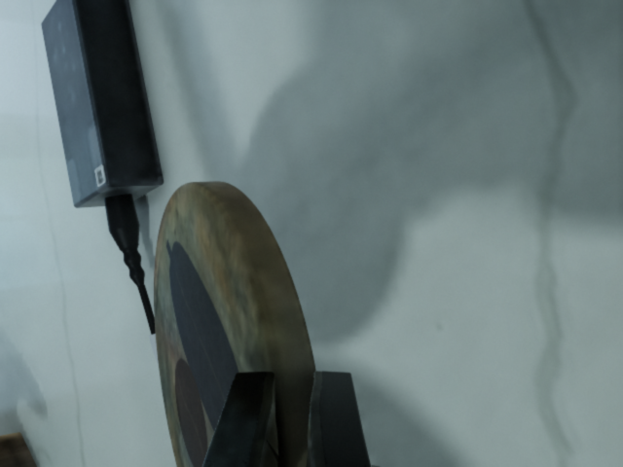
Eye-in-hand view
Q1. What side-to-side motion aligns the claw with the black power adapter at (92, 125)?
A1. About 0.105 m to the left, I think.

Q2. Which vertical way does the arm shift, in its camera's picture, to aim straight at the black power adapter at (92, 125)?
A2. Move up in the image.

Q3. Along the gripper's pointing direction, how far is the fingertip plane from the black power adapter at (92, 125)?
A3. 0.184 m in the pointing direction.

